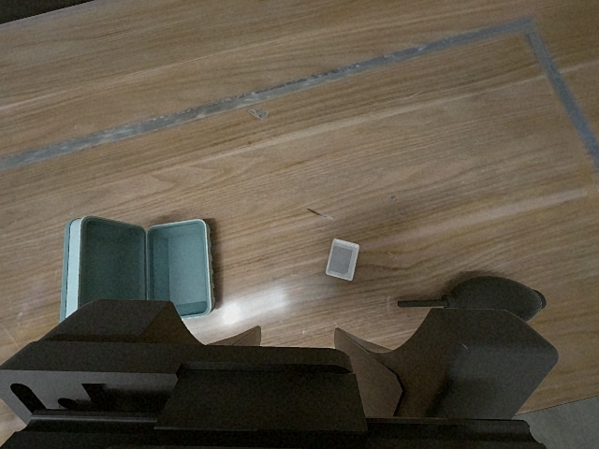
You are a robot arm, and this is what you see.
need to line up on pixel (562, 222), how much each way
(Unit: cm)
=> 33.1 right, 2.6 up
teleop check: sideways distance from claw to the small translucent case located at (344, 260)? (Unit: cm)
=> 5.7 right
Estimate the sideways and vertical offset of pixel (429, 240) from the gripper's line of sight. (Unit: cm)
=> 16.6 right, 0.3 up
